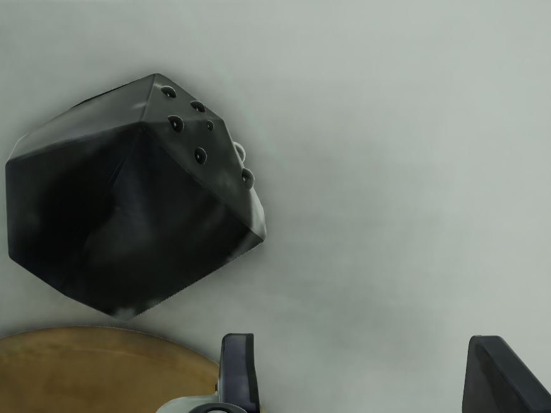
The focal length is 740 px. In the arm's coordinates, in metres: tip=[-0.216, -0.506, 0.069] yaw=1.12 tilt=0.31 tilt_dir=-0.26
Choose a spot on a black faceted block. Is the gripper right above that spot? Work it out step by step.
Black faceted block: at (109, 244)
Going straight down, the gripper lands at: (303, 170)
Error right in the picture ≈ -0.063 m
Error up in the picture ≈ 0.001 m
Picture right, in the arm's axes = (cos(yaw), sin(yaw)) = (cos(1.12), sin(1.12)) = (0.436, 0.900)
Picture up, in the arm's axes = (-sin(yaw), cos(yaw)) = (-0.900, 0.436)
Move = error right × picture right + error up × picture up = -0.063 × (0.436, 0.900) + 0.001 × (-0.900, 0.436) = (-0.028, -0.056) m
Target = tip + move = (-0.216, -0.506) + (-0.028, -0.056) = (-0.244, -0.562) m
Distance to move = √((-0.028)² + (-0.056)²) = 0.063 m
Lined up (within 0.02 m)? 0.063 ≥ 0.02, so no
